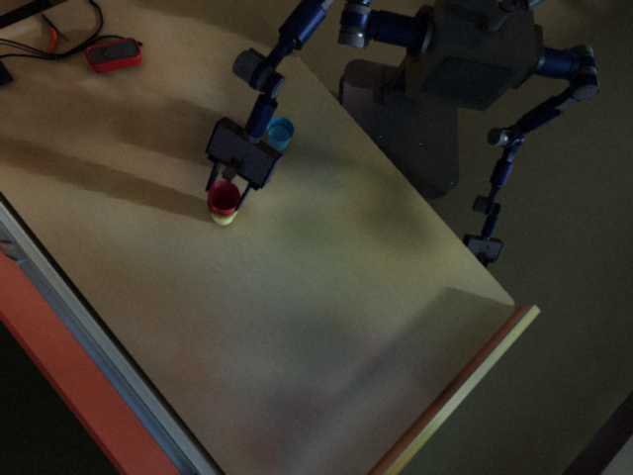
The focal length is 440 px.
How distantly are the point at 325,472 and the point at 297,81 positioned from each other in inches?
43.65

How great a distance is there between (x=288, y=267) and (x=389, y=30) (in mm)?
717

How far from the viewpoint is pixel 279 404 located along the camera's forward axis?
1.125 m

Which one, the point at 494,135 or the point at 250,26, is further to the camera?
the point at 494,135

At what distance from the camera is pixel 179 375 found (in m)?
1.095

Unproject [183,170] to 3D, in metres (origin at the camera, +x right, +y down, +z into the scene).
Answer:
(-0.370, -0.185, 1.234)

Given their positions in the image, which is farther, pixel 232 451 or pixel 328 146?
pixel 328 146

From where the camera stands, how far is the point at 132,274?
1.134 m

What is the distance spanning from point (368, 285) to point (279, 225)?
11.96 inches

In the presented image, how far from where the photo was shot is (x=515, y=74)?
4.247 ft

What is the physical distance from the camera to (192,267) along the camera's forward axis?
1.170m

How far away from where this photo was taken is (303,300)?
1207mm

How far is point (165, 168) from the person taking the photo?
1225mm

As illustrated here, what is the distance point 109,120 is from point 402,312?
97.6 cm

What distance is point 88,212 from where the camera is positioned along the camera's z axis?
1153mm

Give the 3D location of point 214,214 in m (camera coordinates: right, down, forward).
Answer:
(-0.258, -0.059, 1.119)

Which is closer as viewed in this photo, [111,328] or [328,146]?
[111,328]

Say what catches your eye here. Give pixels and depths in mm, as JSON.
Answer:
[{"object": "pink plastic cup", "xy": [227, 198], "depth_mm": 1156}]
